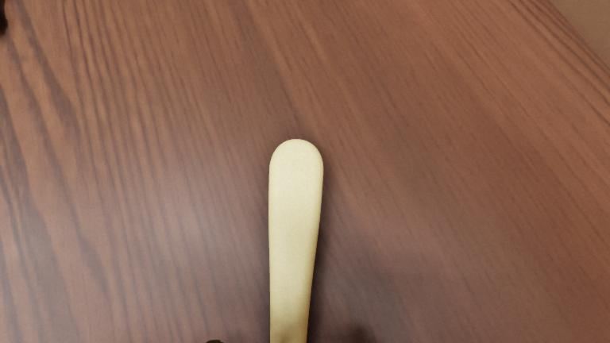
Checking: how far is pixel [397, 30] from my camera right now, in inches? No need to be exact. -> 7 in.
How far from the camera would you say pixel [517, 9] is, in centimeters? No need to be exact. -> 18 cm.
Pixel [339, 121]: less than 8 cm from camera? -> No.
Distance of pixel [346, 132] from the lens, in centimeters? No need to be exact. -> 14 cm.
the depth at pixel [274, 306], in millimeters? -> 109 mm.
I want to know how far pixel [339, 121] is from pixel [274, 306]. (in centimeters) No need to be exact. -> 8 cm.
